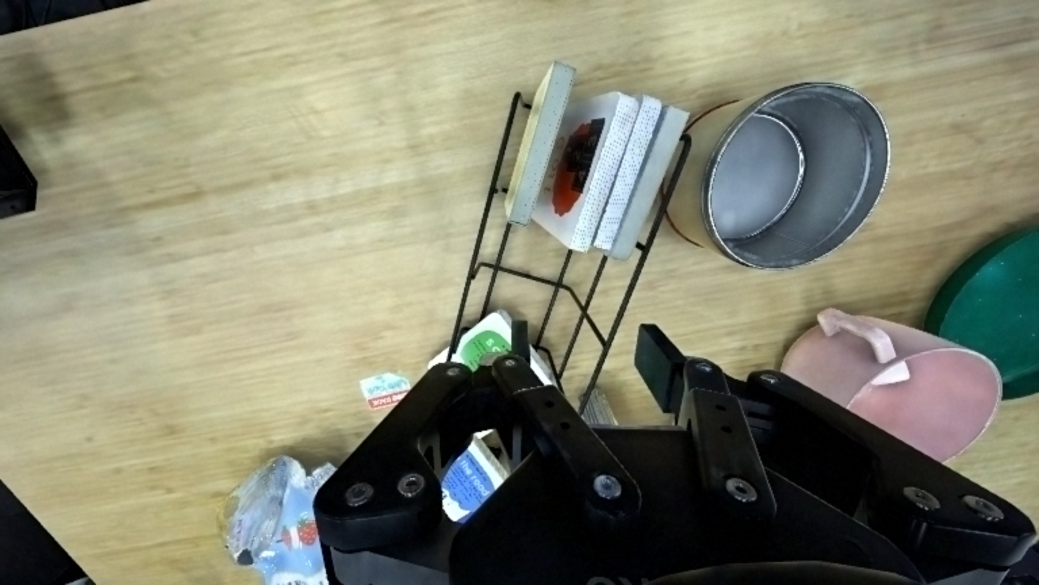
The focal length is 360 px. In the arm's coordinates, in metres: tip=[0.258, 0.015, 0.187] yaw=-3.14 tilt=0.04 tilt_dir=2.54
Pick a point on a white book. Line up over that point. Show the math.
White book: at (528, 155)
Where the gripper would land: (547, 254)
Offset right in the image ≈ -0.026 m
Offset up in the image ≈ 0.081 m
Image right, in the arm's axes = (cos(yaw), sin(yaw)) = (cos(-3.14), sin(-3.14)) = (-1.000, -0.002)
Image up, in the arm's axes = (-sin(yaw), cos(yaw)) = (0.002, -1.000)
Move = offset right * image right + offset up * image up = -0.026 * (-1.000, -0.002) + 0.081 * (0.002, -1.000) = (0.026, -0.081) m
Target = tip + move = (0.258, 0.015) + (0.026, -0.081) = (0.284, -0.066) m
Length of the move = sqrt(0.026^2 + (-0.081)^2) = 0.085 m
Lined up already (within 0.02 m)? 0.085 >= 0.02, so no
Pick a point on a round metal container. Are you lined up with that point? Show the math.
Round metal container: at (828, 172)
Where the gripper would land: (547, 254)
Offset right in the image ≈ 0.196 m
Offset up in the image ≈ 0.078 m
Image right, in the arm's axes = (cos(yaw), sin(yaw)) = (cos(-3.14), sin(-3.14)) = (-1.000, -0.002)
Image up, in the arm's axes = (-sin(yaw), cos(yaw)) = (0.002, -1.000)
Move = offset right * image right + offset up * image up = 0.196 * (-1.000, -0.002) + 0.078 * (0.002, -1.000) = (-0.196, -0.078) m
Target = tip + move = (0.258, 0.015) + (-0.196, -0.078) = (0.062, -0.063) m
Length of the move = sqrt((-0.196)^2 + (-0.078)^2) = 0.211 m
Lined up (within 0.02 m)? 0.211 >= 0.02, so no
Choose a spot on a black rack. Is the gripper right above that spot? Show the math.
Black rack: at (453, 350)
Where the gripper would land: (547, 254)
Offset right in the image ≈ -0.078 m
Offset up in the image ≈ -0.071 m
Image right, in the arm's axes = (cos(yaw), sin(yaw)) = (cos(-3.14), sin(-3.14)) = (-1.000, -0.002)
Image up, in the arm's axes = (-sin(yaw), cos(yaw)) = (0.002, -1.000)
Move = offset right * image right + offset up * image up = -0.078 * (-1.000, -0.002) + (-0.071) * (0.002, -1.000) = (0.078, 0.071) m
Target = tip + move = (0.258, 0.015) + (0.078, 0.071) = (0.336, 0.086) m
Length of the move = sqrt(0.078^2 + 0.071^2) = 0.105 m
Lined up (within 0.02 m)? 0.105 >= 0.02, so no
